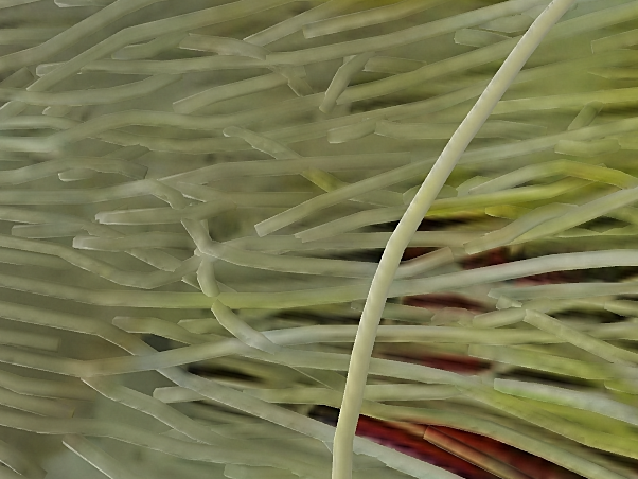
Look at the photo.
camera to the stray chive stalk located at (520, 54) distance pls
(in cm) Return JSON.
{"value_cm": 16.5}
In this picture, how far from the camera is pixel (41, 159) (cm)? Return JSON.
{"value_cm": 23.4}
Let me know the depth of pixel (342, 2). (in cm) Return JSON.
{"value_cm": 21.1}
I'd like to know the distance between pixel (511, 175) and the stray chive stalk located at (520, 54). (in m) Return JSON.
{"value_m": 0.041}
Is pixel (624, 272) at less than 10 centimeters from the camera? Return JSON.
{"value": false}
